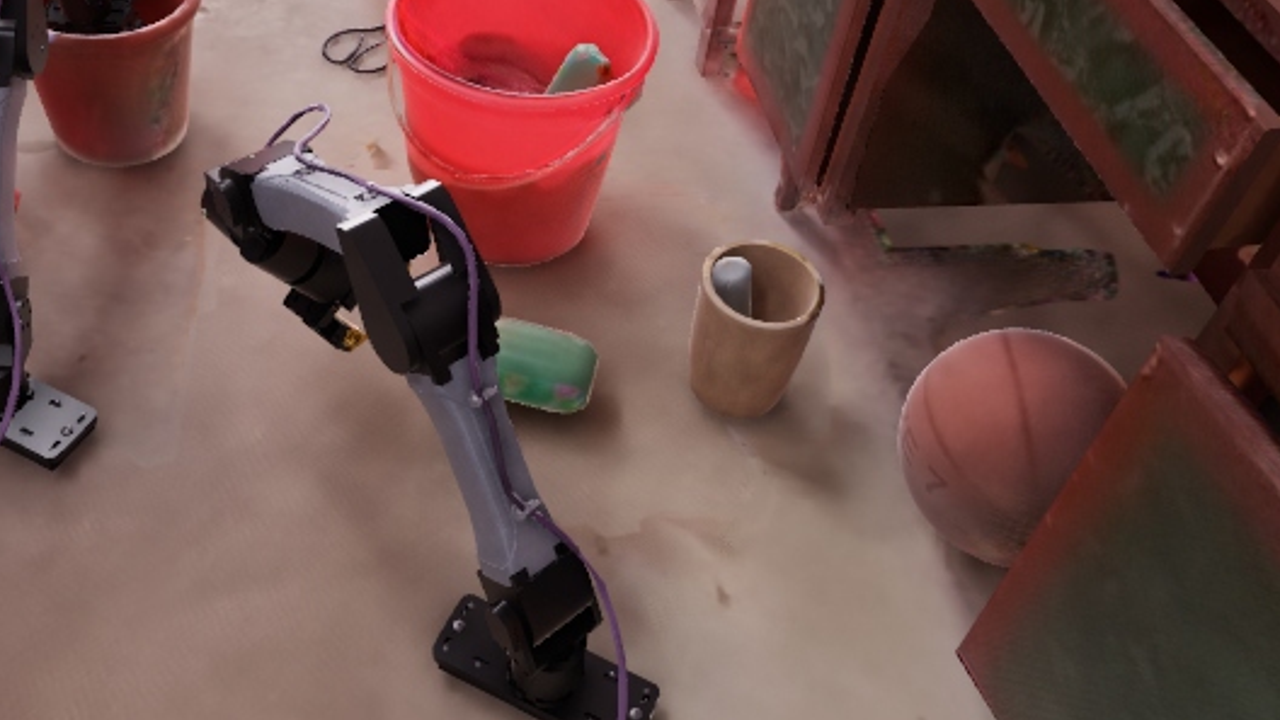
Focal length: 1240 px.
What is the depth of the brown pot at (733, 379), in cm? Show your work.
Physical size ≈ 19.5 cm
Edges: (730, 416), (774, 242)
Size in the image = √((774 − 730)² + (416 − 242)²) = 179 px
Depth = focal length × physical size ÷ size in the image = 1240 × 19.5 ÷ 179 = 135.1 cm
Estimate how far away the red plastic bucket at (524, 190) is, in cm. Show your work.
Physical size ≈ 27.5 cm
Edges: (388, 49), (615, 144)
Size in the image = √((615 − 388)² + (144 − 49)²) = 246 px
Depth = focal length × physical size ÷ size in the image = 1240 × 27.5 ÷ 246 = 138.6 cm
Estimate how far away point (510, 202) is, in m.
1.39
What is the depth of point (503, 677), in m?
1.10
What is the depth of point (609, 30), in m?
1.49
